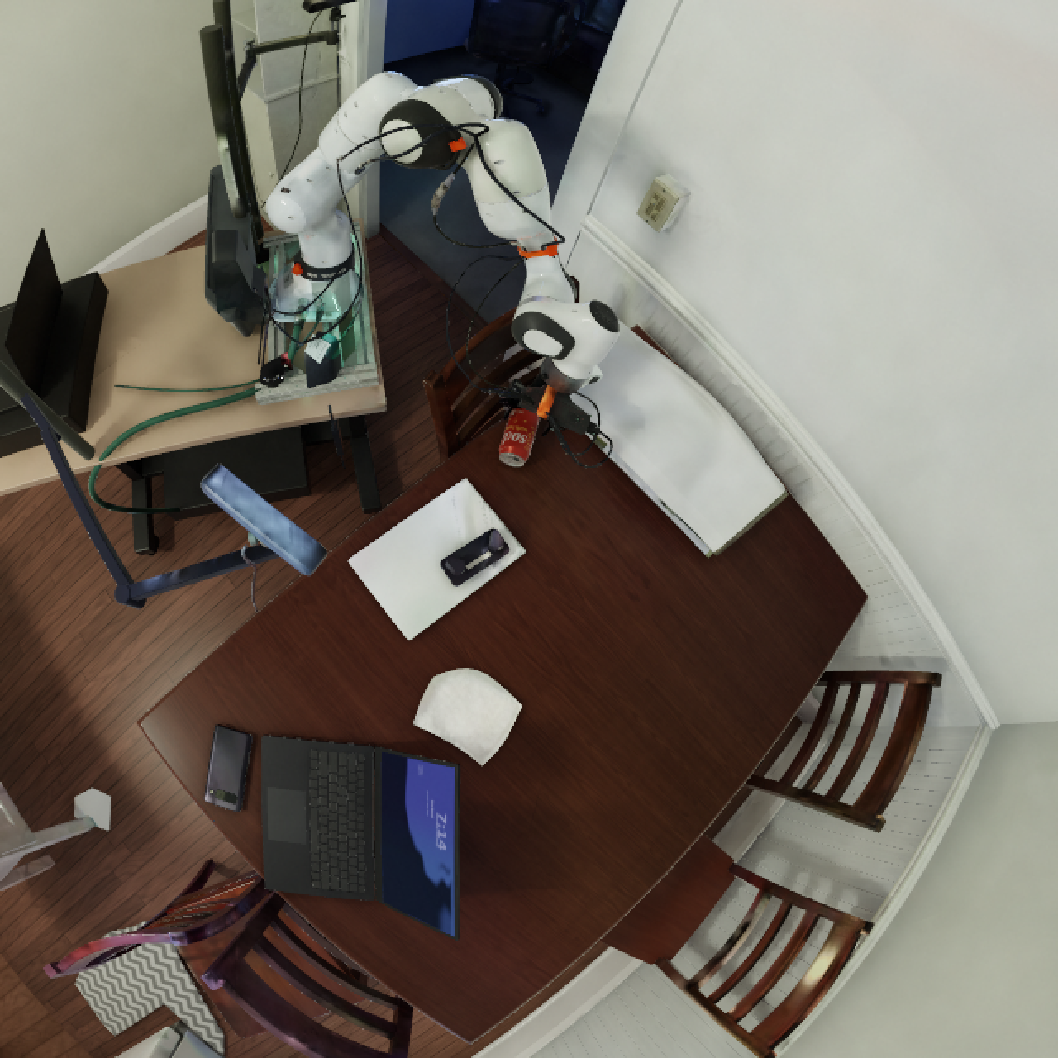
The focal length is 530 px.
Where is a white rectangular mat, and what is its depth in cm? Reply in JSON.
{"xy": [407, 594], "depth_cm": 101.7}
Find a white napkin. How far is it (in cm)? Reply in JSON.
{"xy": [447, 705], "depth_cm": 98.0}
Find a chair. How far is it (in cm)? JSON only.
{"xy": [913, 729], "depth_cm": 101.4}
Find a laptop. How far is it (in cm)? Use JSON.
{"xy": [319, 791], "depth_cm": 87.1}
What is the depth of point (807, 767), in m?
1.71
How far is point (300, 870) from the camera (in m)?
0.81
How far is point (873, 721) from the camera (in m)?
1.13
